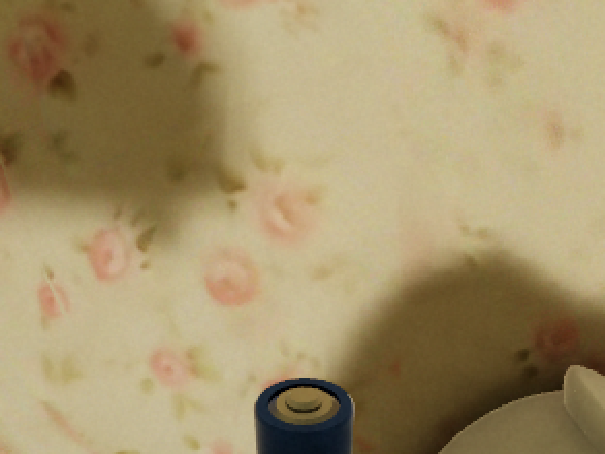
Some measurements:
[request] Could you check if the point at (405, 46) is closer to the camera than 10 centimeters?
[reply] no
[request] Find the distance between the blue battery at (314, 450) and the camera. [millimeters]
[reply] Roughly 67 millimeters from the viewpoint.
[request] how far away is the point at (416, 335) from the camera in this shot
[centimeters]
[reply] I'd estimate 16.8 centimeters.
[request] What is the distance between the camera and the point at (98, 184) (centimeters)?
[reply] Its depth is about 15.7 centimeters.
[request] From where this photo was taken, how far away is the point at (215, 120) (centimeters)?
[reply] Depth: 15.3 centimeters.
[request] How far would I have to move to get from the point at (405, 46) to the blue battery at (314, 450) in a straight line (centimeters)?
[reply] roughly 11.6 centimeters
